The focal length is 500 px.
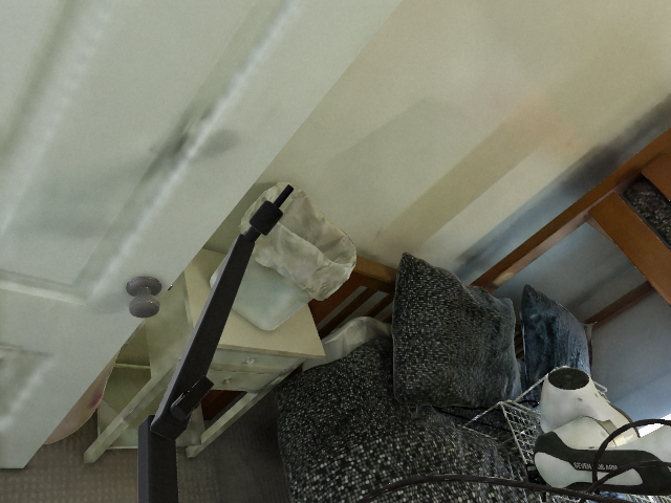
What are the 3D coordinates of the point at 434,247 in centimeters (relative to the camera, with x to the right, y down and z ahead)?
(33.8, -1.3, 170.0)

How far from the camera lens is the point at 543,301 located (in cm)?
187.8

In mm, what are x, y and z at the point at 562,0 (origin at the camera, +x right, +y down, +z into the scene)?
(505, -558, 1106)

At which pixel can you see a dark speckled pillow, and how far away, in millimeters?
(457, 321), 1454 millimeters

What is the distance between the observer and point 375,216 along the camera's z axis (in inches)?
58.08

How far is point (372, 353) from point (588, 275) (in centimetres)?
136.2

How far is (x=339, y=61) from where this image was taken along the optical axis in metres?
0.688

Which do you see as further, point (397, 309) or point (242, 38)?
point (397, 309)

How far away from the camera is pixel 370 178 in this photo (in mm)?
1347

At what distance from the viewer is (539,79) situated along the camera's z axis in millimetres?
1263

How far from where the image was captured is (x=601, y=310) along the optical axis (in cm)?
234.1

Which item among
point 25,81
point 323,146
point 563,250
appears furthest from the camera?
point 563,250

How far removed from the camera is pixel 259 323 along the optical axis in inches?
49.36

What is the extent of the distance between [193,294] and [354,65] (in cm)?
64.4

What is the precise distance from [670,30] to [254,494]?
1.874m

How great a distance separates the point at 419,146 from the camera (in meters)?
1.312

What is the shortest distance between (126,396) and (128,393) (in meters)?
0.013

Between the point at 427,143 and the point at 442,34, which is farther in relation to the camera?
the point at 427,143
